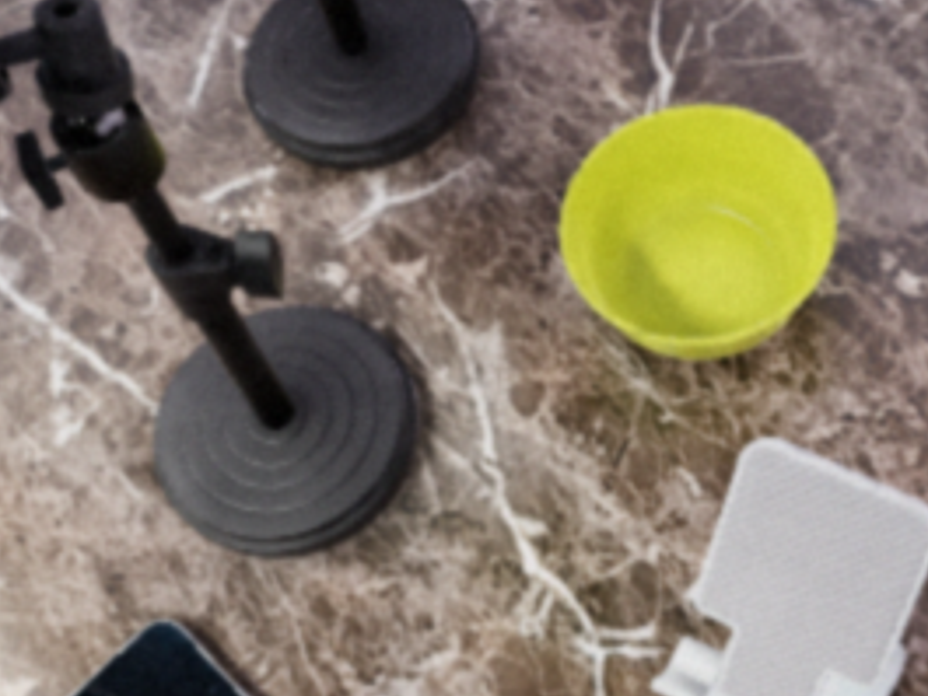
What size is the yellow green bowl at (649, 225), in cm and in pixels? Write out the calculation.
Physical size ≈ 10.9 cm
Edge pixels: (607, 317), (793, 133)
Size in the image = sqrt((793 - 607)^2 + (317 - 133)^2) = 262 px
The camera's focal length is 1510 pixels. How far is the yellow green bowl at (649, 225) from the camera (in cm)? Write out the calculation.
Distance = focal length * physical size / size in the image = 1510 * 10.9 / 262 = 62.8 cm
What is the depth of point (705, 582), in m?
0.481
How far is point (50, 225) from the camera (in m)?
0.708
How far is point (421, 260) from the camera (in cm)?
68.0
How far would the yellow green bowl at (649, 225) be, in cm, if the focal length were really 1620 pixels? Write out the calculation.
Distance = focal length * physical size / size in the image = 1620 * 10.9 / 262 = 67.4 cm
